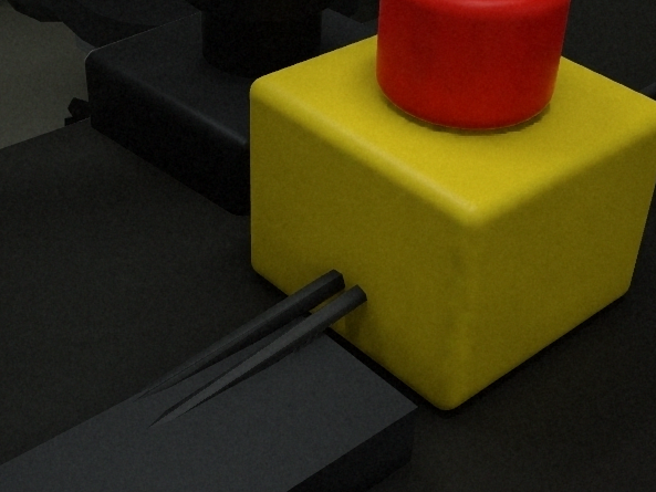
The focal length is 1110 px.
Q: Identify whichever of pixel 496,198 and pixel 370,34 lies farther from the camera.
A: It would be pixel 370,34.
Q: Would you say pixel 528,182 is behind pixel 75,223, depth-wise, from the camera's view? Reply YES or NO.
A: NO
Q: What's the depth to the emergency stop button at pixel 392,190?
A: Around 8.8 inches.
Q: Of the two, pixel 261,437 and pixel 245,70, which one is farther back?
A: Pixel 245,70 is further away.
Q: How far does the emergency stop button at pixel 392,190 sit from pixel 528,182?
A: About 1.1 inches apart.
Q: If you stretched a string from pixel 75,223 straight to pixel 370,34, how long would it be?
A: Estimated: 4.3 inches.
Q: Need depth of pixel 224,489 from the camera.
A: Depth: 8.0 inches.
